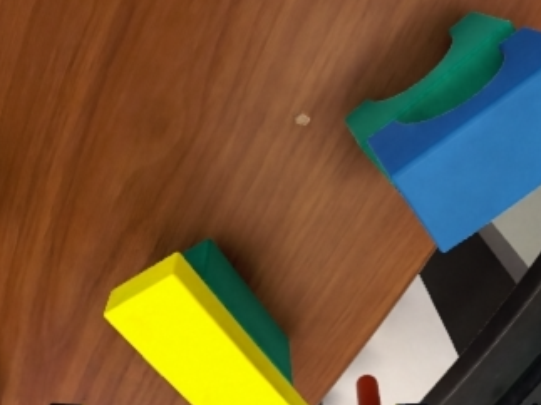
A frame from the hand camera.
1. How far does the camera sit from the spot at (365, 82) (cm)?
17.7cm
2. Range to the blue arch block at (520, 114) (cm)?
12.1cm
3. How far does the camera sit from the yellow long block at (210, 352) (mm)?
167mm
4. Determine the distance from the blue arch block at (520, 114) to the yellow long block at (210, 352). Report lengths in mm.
117mm
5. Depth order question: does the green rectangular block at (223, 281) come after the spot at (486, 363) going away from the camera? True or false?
false
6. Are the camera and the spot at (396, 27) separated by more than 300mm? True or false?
false
